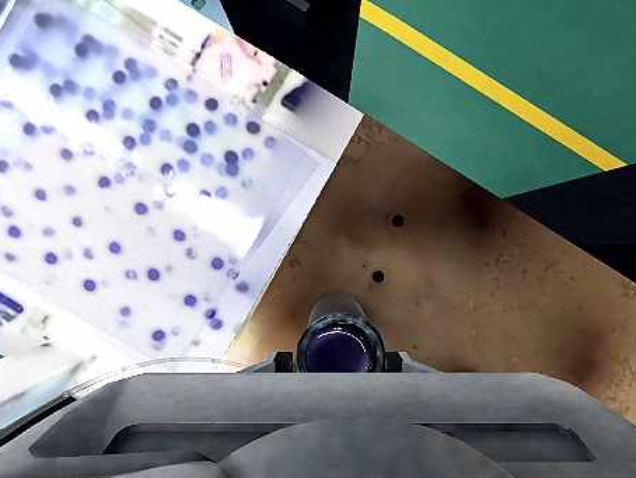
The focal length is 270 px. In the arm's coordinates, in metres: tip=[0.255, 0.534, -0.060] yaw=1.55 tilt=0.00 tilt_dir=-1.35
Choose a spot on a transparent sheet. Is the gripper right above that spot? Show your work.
Transparent sheet: pixel (217, 345)
Spot straight below the gripper: (336, 351)
Offset right in the picture ≈ -0.126 m
Offset up in the picture ≈ -0.033 m, after correcting for the viewing angle (in raw pixels, the point is above the landing spot)
Picture right, in the arm's axes = (cos(yaw), sin(yaw)) = (cos(1.55), sin(1.55)) = (0.021, 1.000)
Picture up, in the arm's axes = (-sin(yaw), cos(yaw)) = (-1.000, 0.021)
Move = offset right * picture right + offset up * picture up = -0.126 * (0.021, 1.000) + (-0.033) * (-1.000, 0.021) = (0.030, -0.127) m
New position = tip + move = (0.255, 0.534) + (0.030, -0.127) = (0.285, 0.407) m
Distance to move = sqrt(0.030^2 + (-0.127)^2) = 0.130 m
Lined up (within 0.02 m)? 0.130 >= 0.02, so no
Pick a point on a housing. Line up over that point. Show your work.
Housing: pixel (334, 306)
Spot straight below the gripper: (336, 351)
Offset right in the picture ≈ -0.001 m
Offset up in the picture ≈ 0.023 m
Picture right, in the arm's axes = (cos(yaw), sin(yaw)) = (cos(1.55), sin(1.55)) = (0.021, 1.000)
Picture up, in the arm's axes = (-sin(yaw), cos(yaw)) = (-1.000, 0.021)
Move = offset right * picture right + offset up * picture up = -0.001 * (0.021, 1.000) + 0.023 * (-1.000, 0.021) = (-0.023, -0.001) m
New position = tip + move = (0.255, 0.534) + (-0.023, -0.001) = (0.232, 0.533) m
Distance to move = sqrt((-0.023)^2 + (-0.001)^2) = 0.023 m
Lined up before moving (within 0.02 m)? 0.023 >= 0.02, so no
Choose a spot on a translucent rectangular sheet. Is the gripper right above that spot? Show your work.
Translucent rectangular sheet: pixel (161, 157)
Spot straight below the gripper: (336, 351)
Offset right in the picture ≈ -0.180 m
Offset up in the picture ≈ 0.166 m
Picture right, in the arm's axes = (cos(yaw), sin(yaw)) = (cos(1.55), sin(1.55)) = (0.021, 1.000)
Picture up, in the arm's axes = (-sin(yaw), cos(yaw)) = (-1.000, 0.021)
Move = offset right * picture right + offset up * picture up = -0.180 * (0.021, 1.000) + 0.166 * (-1.000, 0.021) = (-0.170, -0.177) m
New position = tip + move = (0.255, 0.534) + (-0.170, -0.177) = (0.085, 0.357) m
Distance to move = sqrt((-0.170)^2 + (-0.177)^2) = 0.245 m
Lined up (within 0.02 m)? 0.245 >= 0.02, so no
